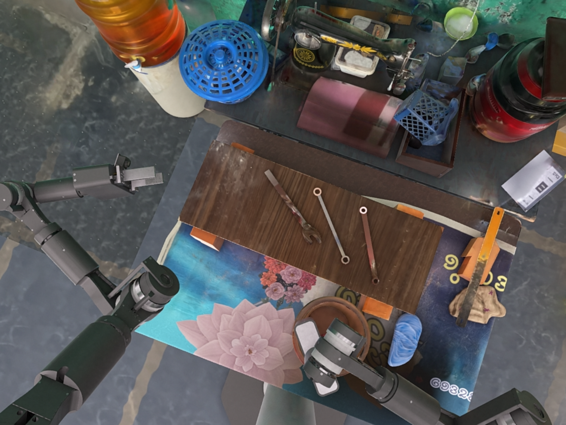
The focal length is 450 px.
Any idea how far the flat rectangular packet at (532,186) is from the blue basket cover at (222,57)? (in cm) Answer in JSON. Answer: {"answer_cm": 87.1}
The spot at (514,108) is how far from the camera? (in cm) Answer in JSON. Answer: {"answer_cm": 102.0}
Tell me the distance from the viewpoint to the small box at (452,63). (in cm) Answer in JSON. Answer: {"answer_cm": 119.2}
How far into the scene is the blue basket cover at (222,57), counting from the camera? (in cm) Answer in JSON. Answer: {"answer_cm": 112.7}
how far the pink folded cloth at (326,105) from the spot at (178,414)
(in cm) Answer in JSON. Answer: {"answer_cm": 143.3}
If I'm looking through this camera, how far away is the brown wooden board at (239,181)? (in cm) Answer in JSON. Answer: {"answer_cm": 108.5}
How much distance separates the camera from the pink folded cloth at (326,105)? (in cm) Answer in JSON. Answer: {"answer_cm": 121.2}
What is the distance between the camera and the flat rectangular packet at (532,186)? (in cm) Answer in JSON. Answer: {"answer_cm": 119.4}
